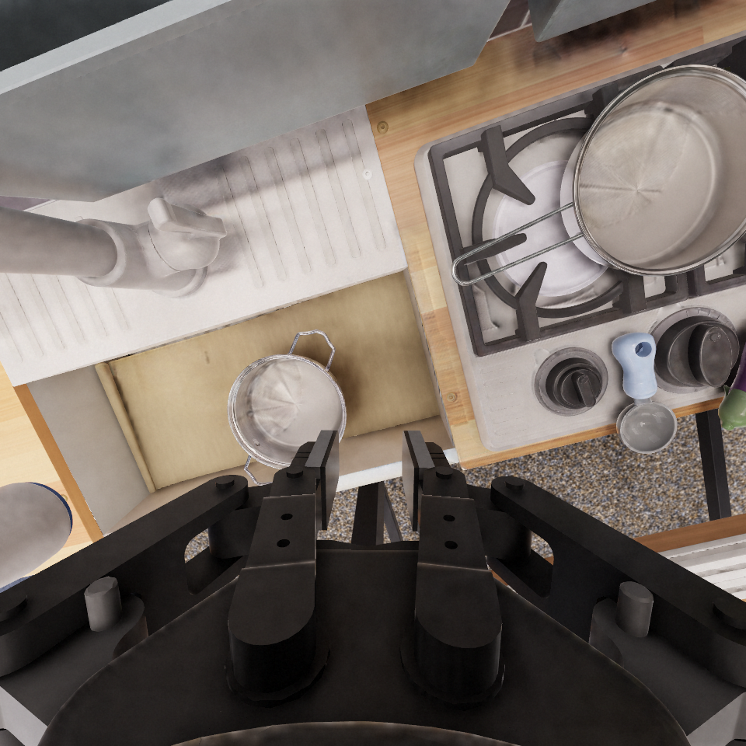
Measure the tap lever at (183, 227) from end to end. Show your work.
Actual size ≈ 3.6 cm
Edges: (167, 263), (194, 206)
Size in the image = √((194 − 167)² + (263 − 206)²) = 63 px
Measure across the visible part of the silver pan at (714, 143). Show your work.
Actual size ≈ 8.8 cm
Edges: (572, 153), (691, 270)
Size in the image = √((691 − 572)² + (270 − 153)²) = 167 px
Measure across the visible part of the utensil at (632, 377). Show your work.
Actual size ≈ 8.5 cm
Edges: (621, 335), (654, 452)
Size in the image = √((654 − 621)² + (452 − 335)²) = 122 px
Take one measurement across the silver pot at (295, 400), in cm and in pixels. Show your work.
Actual size ≈ 10.2 cm
Edges: (234, 437), (335, 377)
Size in the image = √((335 − 234)² + (437 − 377)²) = 117 px
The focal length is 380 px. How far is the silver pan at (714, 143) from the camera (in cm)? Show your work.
Depth = focal length × actual size / size in the image = 380 × 8.8 / 167 = 20.0 cm
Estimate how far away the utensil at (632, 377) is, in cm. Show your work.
Depth = focal length × actual size / size in the image = 380 × 8.5 / 122 = 26.5 cm
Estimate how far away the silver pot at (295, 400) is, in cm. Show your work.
Depth = focal length × actual size / size in the image = 380 × 10.2 / 117 = 33.1 cm
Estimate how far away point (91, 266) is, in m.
0.185
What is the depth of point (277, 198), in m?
0.259
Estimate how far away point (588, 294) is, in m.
0.252
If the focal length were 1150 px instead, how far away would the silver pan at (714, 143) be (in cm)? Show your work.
Depth = focal length × actual size / size in the image = 1150 × 8.8 / 167 = 60.6 cm
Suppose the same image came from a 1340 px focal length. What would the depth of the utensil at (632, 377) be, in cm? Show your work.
Depth = focal length × actual size / size in the image = 1340 × 8.5 / 122 = 93.4 cm
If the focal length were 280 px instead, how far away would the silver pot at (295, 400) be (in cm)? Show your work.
Depth = focal length × actual size / size in the image = 280 × 10.2 / 117 = 24.4 cm
